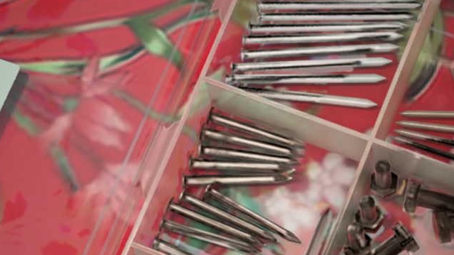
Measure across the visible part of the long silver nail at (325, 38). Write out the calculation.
Actual size: about 6.5 cm
Opposite edges: (242, 40), (397, 38)
Apparent size = sqrt((397 - 242)^2 + (40 - 38)^2) = 155 px
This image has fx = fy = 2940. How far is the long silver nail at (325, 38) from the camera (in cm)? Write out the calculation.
Distance from the camera = focal length * actual size / apparent size = 2940 * 6.5 / 155 = 123.3 cm
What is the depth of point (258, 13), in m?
1.229
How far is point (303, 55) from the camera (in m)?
1.226
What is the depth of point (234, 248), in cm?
120.2
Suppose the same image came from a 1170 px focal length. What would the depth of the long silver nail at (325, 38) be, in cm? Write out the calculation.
Distance from the camera = focal length * actual size / apparent size = 1170 * 6.5 / 155 = 49.1 cm
